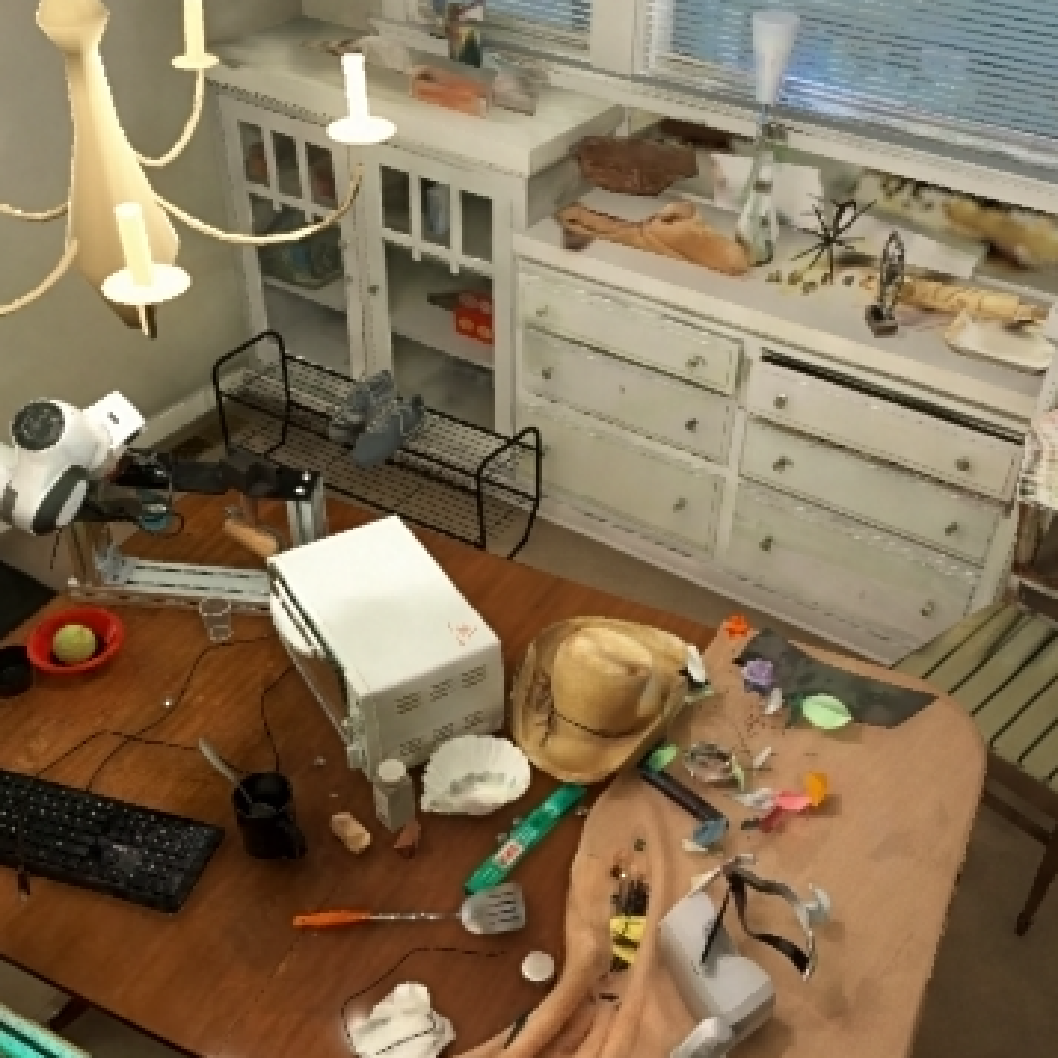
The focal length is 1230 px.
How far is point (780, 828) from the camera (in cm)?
178.2
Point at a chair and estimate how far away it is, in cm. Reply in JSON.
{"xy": [1015, 662], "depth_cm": 255.4}
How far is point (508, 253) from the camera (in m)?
3.19
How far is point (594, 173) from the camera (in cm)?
313.8
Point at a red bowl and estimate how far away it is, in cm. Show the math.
Pixel: (42, 644)
Edges: (46, 669), (105, 610)
Span in pixels = sqrt((105 - 46)^2 + (669 - 610)^2) = 83 px
Actual span ≈ 14.2 cm
Distance from the camera = focal length * actual span / span in pixels = 1230 * 14.2 / 83 = 210.4 cm
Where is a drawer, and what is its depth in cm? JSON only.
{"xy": [558, 303], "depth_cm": 313.6}
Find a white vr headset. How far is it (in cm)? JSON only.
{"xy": [691, 970], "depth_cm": 153.3}
